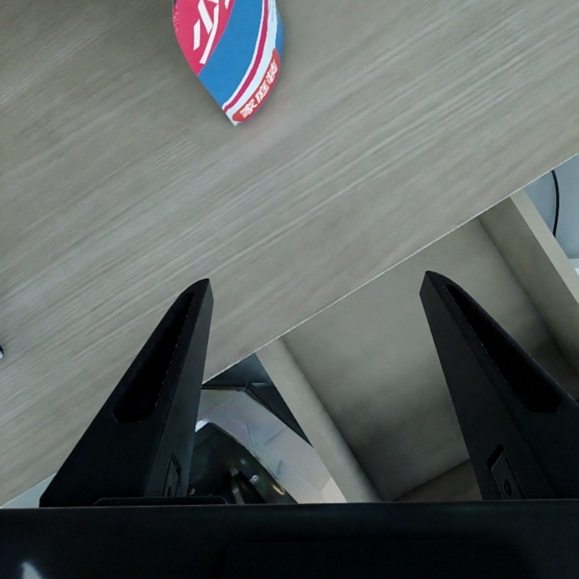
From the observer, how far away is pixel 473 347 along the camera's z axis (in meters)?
0.089

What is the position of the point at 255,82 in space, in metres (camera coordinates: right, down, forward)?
(-0.022, -0.135, 0.256)

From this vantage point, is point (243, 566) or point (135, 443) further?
point (135, 443)

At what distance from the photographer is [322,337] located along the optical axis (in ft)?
1.372

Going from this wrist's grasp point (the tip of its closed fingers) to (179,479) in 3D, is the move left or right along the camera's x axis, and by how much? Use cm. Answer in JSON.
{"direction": "left", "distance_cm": 3.2}

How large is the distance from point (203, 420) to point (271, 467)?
0.173 meters

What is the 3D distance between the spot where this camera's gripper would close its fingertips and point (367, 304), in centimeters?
29.9

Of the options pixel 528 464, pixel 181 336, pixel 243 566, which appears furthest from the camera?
pixel 181 336

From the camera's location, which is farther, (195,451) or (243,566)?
(195,451)

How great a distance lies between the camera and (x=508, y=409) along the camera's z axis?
7.5cm

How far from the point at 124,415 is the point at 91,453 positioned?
12 mm

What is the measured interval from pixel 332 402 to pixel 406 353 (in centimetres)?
9.4

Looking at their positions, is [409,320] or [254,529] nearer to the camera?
[254,529]

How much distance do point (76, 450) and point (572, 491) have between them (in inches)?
3.23

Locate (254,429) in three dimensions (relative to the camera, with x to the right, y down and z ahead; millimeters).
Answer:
(-73, 293, 821)

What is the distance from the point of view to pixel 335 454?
0.349 metres

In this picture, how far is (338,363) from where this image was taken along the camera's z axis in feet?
1.370

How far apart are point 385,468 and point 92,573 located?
0.423 meters

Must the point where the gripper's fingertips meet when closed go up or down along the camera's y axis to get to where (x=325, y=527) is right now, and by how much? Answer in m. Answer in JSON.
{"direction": "down", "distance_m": 0.031}

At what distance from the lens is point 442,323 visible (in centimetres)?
10.6

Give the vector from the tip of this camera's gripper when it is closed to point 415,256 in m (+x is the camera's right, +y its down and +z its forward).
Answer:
(0.122, -0.032, 0.283)

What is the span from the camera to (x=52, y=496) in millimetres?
62

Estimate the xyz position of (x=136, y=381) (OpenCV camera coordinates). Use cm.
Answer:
(-3.4, 2.1, 8.8)

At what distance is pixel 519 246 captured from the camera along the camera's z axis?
35.3cm

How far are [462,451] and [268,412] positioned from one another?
19.36 inches

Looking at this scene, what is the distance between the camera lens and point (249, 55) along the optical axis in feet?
0.777

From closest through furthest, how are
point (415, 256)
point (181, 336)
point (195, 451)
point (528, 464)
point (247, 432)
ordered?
point (528, 464), point (181, 336), point (415, 256), point (247, 432), point (195, 451)
